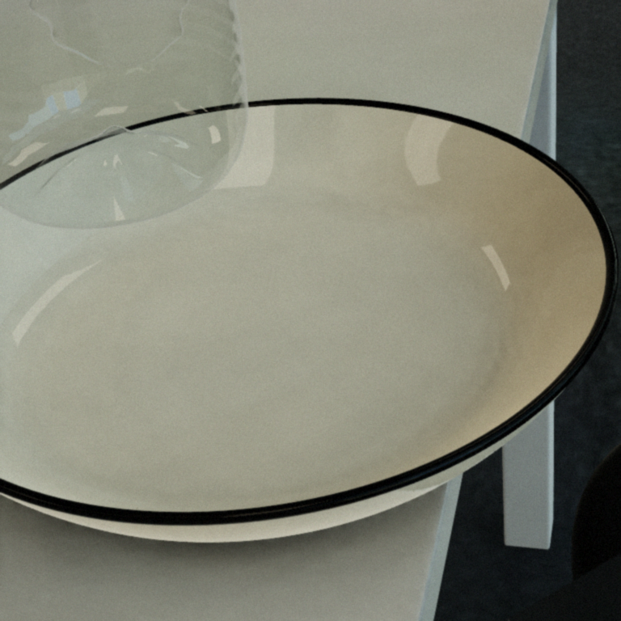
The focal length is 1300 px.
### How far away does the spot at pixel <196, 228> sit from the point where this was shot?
roughly 393 millimeters

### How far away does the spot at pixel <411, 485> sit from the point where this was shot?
roughly 262 millimeters

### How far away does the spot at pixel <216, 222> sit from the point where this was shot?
roughly 394 millimeters

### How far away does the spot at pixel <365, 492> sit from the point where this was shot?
roughly 258 millimeters

